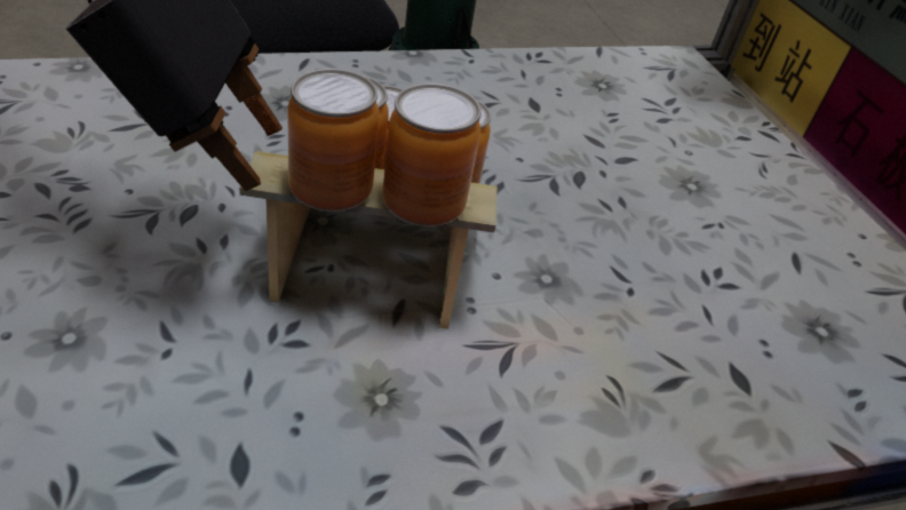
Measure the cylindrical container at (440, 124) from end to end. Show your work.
Real size ~ 10.3 cm
Edges: (416, 223), (443, 84)
Size in pixels = sqrt((443 - 416)**2 + (223 - 84)**2) = 142 px
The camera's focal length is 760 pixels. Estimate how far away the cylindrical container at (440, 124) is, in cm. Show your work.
Depth = focal length * real size / size in pixels = 760 * 10.3 / 142 = 55.1 cm
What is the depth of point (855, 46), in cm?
97.5
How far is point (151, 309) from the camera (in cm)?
65.8
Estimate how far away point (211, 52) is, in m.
0.53
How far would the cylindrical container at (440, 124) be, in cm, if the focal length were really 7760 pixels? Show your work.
Depth = focal length * real size / size in pixels = 7760 * 10.3 / 142 = 562.9 cm
